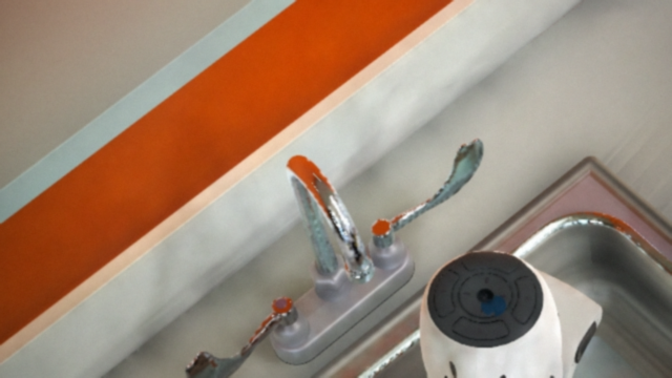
Prompt: How far back from the lens is the faucet handle at pixel (215, 366) (m)? Just the number.
Response: 1.58

Prompt: How far off is the faucet spout at pixel (310, 201) from pixel (308, 244) (m)? Just the number.
Response: 0.18

Prompt: Determine the distance from pixel (416, 175) to the faucet handle at pixel (215, 366). In m, please. Just the number.
Response: 0.28

Prompt: I'd like the distance from the camera to the faucet spout at pixel (310, 201). In m, please. Just the number.
Response: 1.55

